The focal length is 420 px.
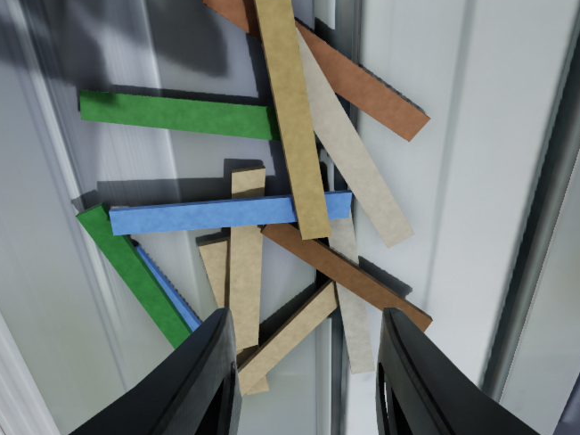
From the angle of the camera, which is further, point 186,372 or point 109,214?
point 109,214

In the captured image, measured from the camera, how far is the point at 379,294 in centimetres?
17.2

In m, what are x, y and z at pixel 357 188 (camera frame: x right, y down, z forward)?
(0.025, -0.011, 0.153)

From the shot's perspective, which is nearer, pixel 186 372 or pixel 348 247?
pixel 186 372

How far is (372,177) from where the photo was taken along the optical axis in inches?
5.94

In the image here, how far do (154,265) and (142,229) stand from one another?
0.024 meters

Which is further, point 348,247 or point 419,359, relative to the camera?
point 348,247

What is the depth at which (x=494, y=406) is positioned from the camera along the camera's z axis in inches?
2.31

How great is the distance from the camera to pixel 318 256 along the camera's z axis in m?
0.164

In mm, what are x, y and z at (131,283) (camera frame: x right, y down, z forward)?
(-63, 26, 168)

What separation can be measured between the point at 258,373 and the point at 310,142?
11.5 cm

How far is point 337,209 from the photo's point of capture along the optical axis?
15.5cm

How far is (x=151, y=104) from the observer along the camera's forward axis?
0.138m

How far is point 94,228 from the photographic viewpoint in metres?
0.157

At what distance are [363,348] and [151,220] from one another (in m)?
0.107

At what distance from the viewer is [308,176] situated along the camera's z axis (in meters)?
0.144

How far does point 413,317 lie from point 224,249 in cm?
8.4

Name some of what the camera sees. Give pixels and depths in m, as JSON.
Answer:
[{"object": "golden tan bar", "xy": [295, 143], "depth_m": 0.138}, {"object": "pale grey bar", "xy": [361, 184], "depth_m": 0.152}, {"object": "green bar", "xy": [94, 102], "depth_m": 0.137}, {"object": "reddish-brown bar", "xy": [345, 72], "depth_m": 0.136}, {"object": "blue bar", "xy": [149, 218], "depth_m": 0.151}]
